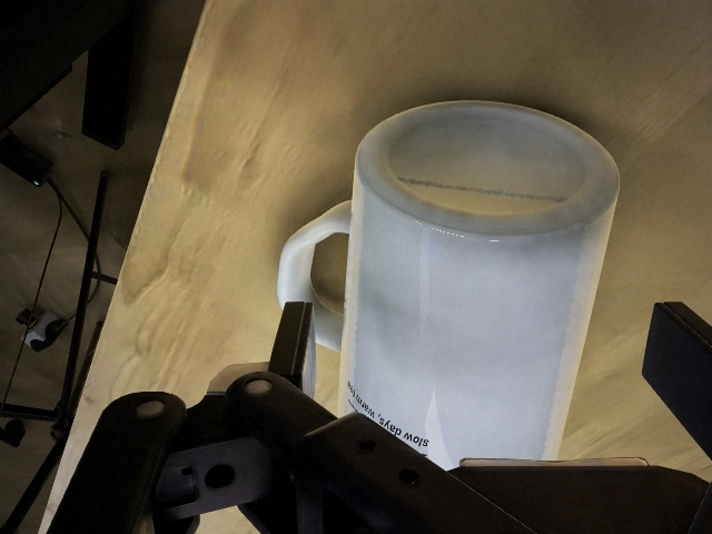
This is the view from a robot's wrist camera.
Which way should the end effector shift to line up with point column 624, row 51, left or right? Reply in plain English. My answer: right.
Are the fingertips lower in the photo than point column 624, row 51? Yes.
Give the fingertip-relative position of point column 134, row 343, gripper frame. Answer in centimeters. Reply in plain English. Roughly 15.1 cm to the left, 8.5 cm down and 14.0 cm forward.
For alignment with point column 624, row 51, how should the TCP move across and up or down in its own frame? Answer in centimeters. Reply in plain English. To center point column 624, row 51 on the tool axis, the gripper moves 4.2 cm to the right and 6.7 cm up.
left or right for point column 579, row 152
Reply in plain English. I'm going with right.
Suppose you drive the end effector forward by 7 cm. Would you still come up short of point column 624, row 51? No.
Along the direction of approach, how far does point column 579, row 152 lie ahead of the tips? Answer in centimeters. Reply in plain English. 1.1 cm in the pointing direction.
